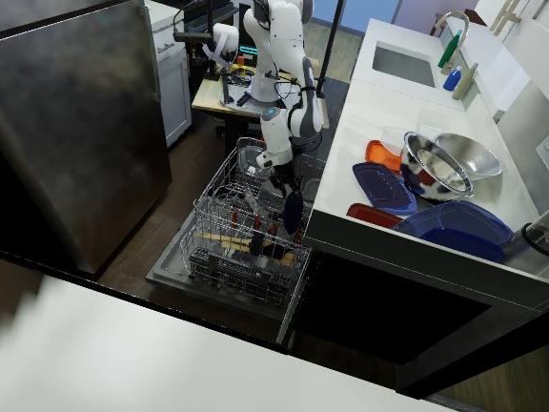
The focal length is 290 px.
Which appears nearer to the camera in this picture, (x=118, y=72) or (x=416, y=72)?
(x=118, y=72)

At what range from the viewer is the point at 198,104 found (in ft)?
4.920

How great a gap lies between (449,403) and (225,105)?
1.822m

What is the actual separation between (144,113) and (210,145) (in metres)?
0.971

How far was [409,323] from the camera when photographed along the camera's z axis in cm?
108.0

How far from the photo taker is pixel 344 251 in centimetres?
77.9

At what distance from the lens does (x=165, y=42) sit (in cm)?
180.9

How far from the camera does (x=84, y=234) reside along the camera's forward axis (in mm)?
1379

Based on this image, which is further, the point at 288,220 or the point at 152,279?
the point at 152,279

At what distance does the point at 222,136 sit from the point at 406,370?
2138 millimetres

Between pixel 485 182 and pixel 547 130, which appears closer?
pixel 547 130

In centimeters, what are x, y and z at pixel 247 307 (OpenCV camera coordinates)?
(-12.1, 48.0, 140.8)

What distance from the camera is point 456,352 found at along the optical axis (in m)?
1.005

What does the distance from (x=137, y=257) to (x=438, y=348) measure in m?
1.556

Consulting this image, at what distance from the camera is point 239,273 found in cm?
127.5

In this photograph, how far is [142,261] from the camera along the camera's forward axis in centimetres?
170.0

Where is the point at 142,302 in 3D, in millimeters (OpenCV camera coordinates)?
(-631, 470, 1492)
